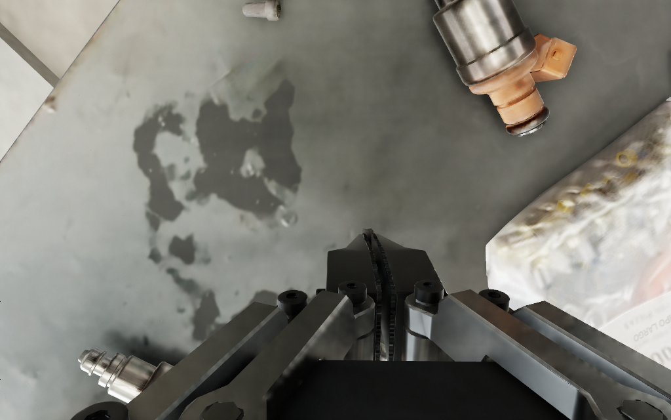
Question: does the fuel injector at <491, 29> exceed 30 centimeters in distance from the camera
Write 1 for yes and 0 for no.
Answer: 0

Question: The small off-white cylinder at <265, 8> is how far from the camera? Answer in a sentence.
Answer: It's about 14.6 centimeters away.

Question: Relative to the camera, is the point at <183, 155> farther off than the point at <150, 362>? Write 1 for yes and 0 for no.
Answer: 0

Question: What distance separates the fuel injector at <491, 29> from the small off-white cylinder at <265, 8>? Tell me briefly.
Answer: Around 7.3 centimeters.

Question: Tell me how far into the scene the point at <606, 94> sits, measured from the camera. Answer in a sentence.
Answer: Its depth is about 15.7 centimeters.

Question: How far away does the point at <666, 54> sit from the point where this was shot? Tell me briefly.
Answer: 15.3 centimeters.

Question: Distance of the point at <369, 304> from the lens? Tell me briefly.
Answer: Roughly 9.4 centimeters from the viewpoint.

Question: What's the camera's distance to the point at <420, 34>? Answer in a sentence.
Answer: I'd estimate 15.3 centimeters.

